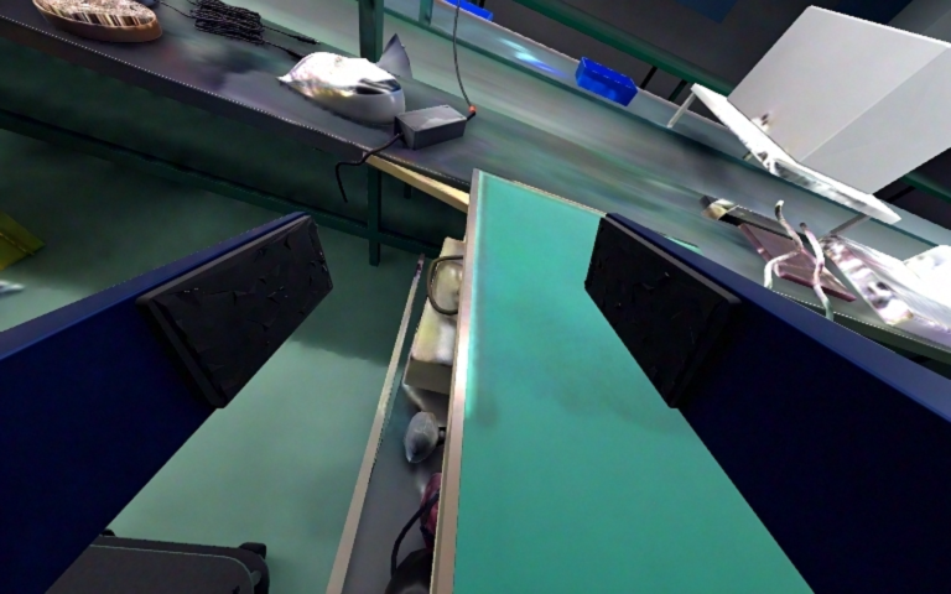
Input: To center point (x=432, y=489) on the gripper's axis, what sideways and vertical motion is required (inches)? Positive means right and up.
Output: (-2.1, -15.7)
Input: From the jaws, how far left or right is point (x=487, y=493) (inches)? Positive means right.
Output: +0.6
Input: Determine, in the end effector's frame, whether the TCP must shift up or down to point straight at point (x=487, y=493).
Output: down
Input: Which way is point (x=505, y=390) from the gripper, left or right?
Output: right
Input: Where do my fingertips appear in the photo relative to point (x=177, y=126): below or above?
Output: below
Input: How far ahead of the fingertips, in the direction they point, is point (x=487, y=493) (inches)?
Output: 0.9
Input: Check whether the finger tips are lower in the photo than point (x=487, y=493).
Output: no
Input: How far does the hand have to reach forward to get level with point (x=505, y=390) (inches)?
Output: 3.8
